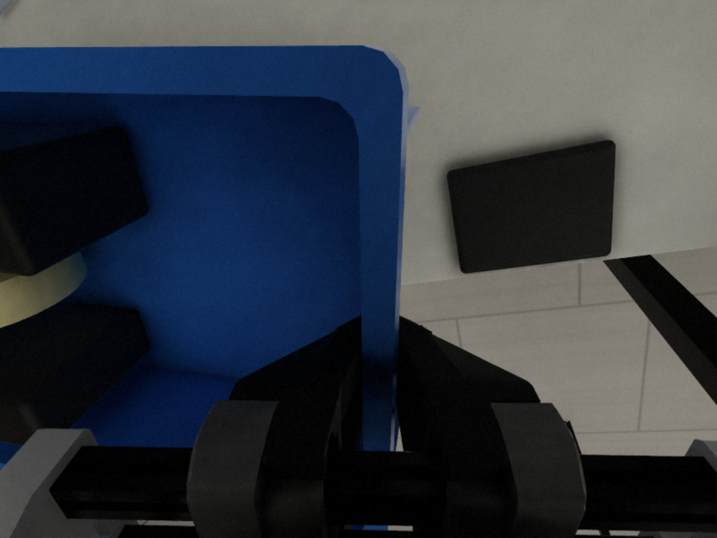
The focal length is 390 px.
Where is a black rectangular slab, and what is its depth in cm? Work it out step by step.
Pixel: (545, 210)
Opposite edges: (530, 154), (546, 263)
Apparent size = sqrt((546 - 530)**2 + (263 - 154)**2) = 110 px
Real size ~ 6.9 cm
Depth = focal length * real size / apparent size = 390 * 6.9 / 110 = 24.5 cm
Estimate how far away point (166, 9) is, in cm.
21.8
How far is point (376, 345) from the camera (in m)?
0.11
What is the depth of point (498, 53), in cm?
20.3
